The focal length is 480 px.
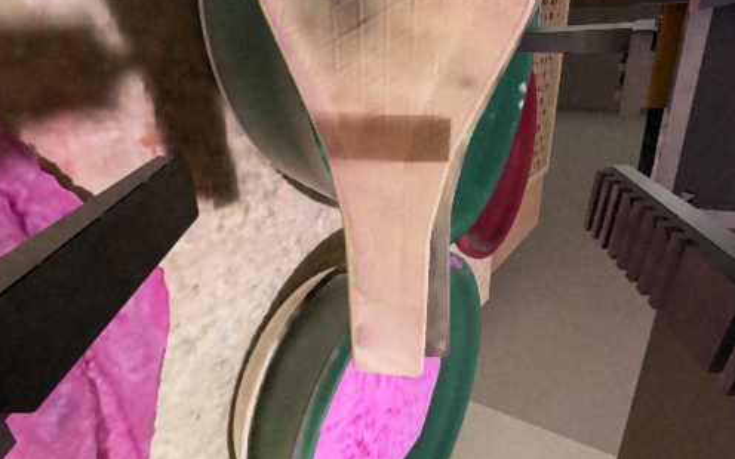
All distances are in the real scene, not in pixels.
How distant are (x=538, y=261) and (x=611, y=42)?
1189 mm

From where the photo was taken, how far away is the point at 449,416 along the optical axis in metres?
0.663

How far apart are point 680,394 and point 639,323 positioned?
22.1 cm

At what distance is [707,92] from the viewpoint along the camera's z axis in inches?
5.57

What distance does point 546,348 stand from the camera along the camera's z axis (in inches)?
36.29

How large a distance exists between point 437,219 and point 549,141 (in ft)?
3.569

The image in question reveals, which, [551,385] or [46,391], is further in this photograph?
[551,385]

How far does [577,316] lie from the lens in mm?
1021

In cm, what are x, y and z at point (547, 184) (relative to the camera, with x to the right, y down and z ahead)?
(71.3, -17.0, 186.9)

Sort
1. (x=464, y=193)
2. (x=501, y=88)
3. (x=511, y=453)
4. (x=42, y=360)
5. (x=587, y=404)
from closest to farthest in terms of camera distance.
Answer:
(x=42, y=360)
(x=464, y=193)
(x=501, y=88)
(x=511, y=453)
(x=587, y=404)

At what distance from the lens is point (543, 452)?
68.9cm

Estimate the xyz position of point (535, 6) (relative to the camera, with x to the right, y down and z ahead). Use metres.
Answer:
(0.049, -0.064, 0.143)

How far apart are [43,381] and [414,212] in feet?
0.356

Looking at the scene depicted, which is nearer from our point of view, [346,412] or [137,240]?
[137,240]

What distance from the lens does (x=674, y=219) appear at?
70 mm

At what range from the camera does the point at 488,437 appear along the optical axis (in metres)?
0.723

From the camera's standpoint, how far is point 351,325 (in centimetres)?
16.9

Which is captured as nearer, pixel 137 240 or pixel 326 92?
pixel 137 240

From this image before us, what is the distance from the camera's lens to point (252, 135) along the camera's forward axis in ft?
1.317

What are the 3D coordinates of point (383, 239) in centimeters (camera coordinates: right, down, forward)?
(0.6, 0.4, 15.3)

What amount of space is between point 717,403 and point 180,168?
0.965 metres

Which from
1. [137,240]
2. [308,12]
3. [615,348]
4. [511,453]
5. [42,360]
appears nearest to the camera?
[42,360]

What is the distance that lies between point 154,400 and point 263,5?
0.846 feet
